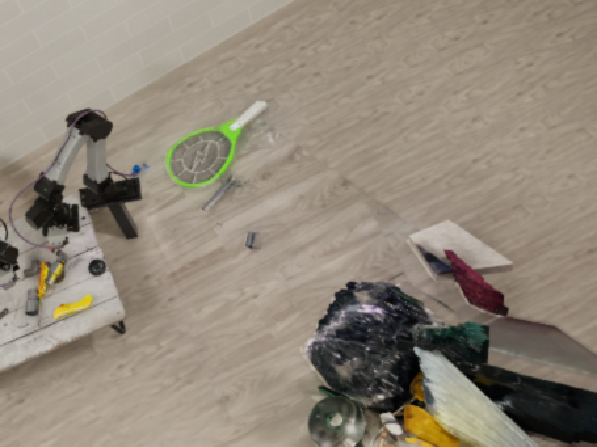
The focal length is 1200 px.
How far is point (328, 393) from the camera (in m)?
3.808
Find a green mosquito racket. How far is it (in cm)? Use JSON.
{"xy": [196, 152], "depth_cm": 438.5}
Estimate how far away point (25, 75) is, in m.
4.187
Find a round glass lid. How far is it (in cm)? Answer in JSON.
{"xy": [333, 425], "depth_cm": 365.5}
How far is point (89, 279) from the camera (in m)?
3.908
